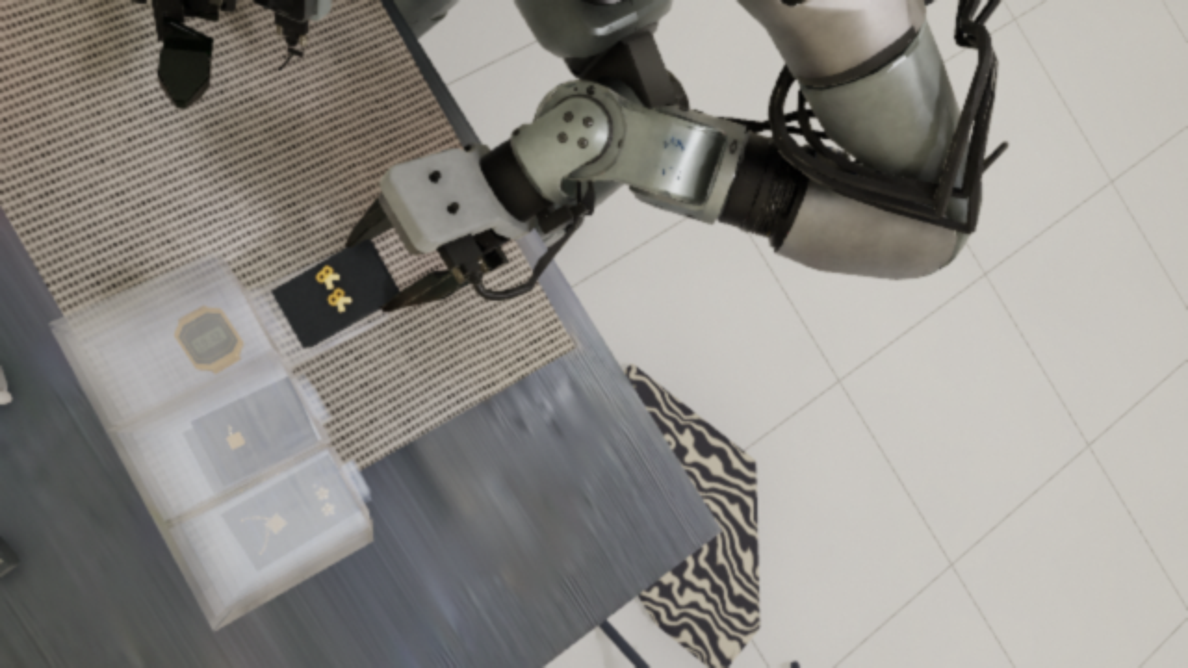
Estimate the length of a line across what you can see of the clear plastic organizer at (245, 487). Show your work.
True size ≈ 18.4 cm
Opposite edges: (188, 263), (345, 556)
Size in the image = √((345 - 188)² + (556 - 263)²) = 332 px
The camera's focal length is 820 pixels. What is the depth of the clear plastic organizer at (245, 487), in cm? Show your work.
Distance = focal length × true size / size in the image = 820 × 18.4 / 332 = 45.4 cm
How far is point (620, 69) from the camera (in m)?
0.719
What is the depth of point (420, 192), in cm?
44.5
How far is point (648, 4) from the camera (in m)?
0.676
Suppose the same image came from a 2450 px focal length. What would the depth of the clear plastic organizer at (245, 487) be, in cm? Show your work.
Distance = focal length × true size / size in the image = 2450 × 18.4 / 332 = 135.8 cm
